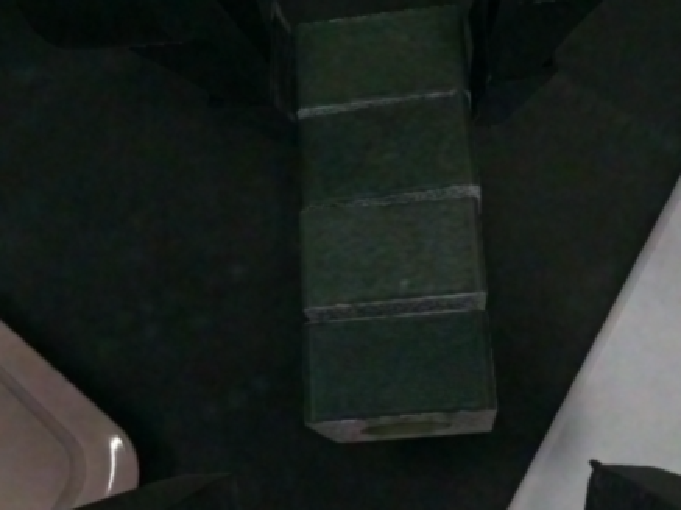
alignment move for the green sushi slice at (390, 61)?
Answer: left 0.2 inches, up 2.7 inches
how far is the spot at (335, 437) off the gripper centerline, left or right?
Answer: left 0.6 inches
Report the distance the green sushi slice at (390, 61) lies ahead of the fingertips along the gripper's heading.
Answer: 2.4 inches
